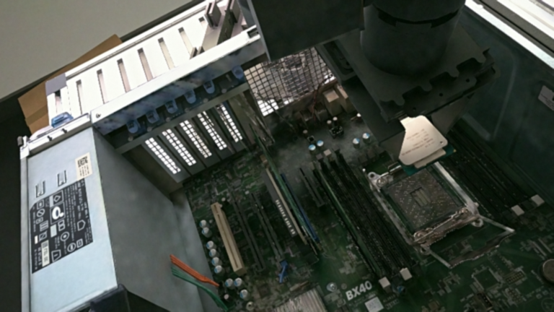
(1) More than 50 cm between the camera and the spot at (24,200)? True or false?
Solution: False.
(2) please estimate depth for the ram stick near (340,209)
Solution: 39.4 cm.
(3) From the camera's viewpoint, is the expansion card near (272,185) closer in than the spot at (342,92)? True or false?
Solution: True.
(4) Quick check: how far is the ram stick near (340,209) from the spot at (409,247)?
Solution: About 7.3 cm apart.
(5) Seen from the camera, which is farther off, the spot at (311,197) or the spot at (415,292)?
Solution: The spot at (311,197) sits farther back.
